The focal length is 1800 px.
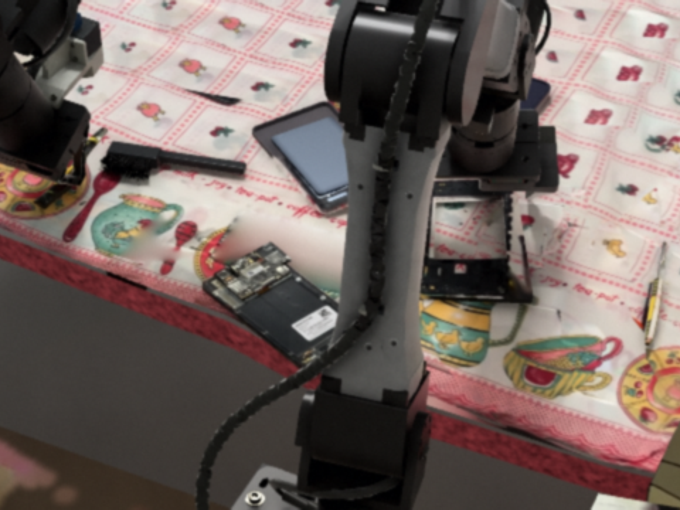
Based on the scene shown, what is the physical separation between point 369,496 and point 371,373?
0.317 ft

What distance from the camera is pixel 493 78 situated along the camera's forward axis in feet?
4.417

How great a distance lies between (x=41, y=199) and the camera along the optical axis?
162.4 centimetres

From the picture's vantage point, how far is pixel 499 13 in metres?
1.293

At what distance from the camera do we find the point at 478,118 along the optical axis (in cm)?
141.2

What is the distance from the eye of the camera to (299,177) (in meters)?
1.653

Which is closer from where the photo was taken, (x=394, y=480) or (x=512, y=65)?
(x=394, y=480)

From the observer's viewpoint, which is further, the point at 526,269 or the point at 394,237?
the point at 526,269

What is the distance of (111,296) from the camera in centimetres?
159.5

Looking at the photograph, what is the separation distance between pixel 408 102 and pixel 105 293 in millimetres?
549

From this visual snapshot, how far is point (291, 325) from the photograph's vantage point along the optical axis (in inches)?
59.22

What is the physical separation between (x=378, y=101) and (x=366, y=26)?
48mm

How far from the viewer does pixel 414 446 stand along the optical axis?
122.9 cm

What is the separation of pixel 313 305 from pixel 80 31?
12.48 inches

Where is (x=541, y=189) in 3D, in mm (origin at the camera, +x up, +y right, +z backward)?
(56, 172, -1532)

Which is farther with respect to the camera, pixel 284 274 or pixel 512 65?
pixel 284 274

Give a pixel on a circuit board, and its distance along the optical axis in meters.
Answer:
[272,261], 1.557 meters

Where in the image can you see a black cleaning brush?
(129, 152)

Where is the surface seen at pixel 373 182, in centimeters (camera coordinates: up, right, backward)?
(4.7, 2.1, -115.4)
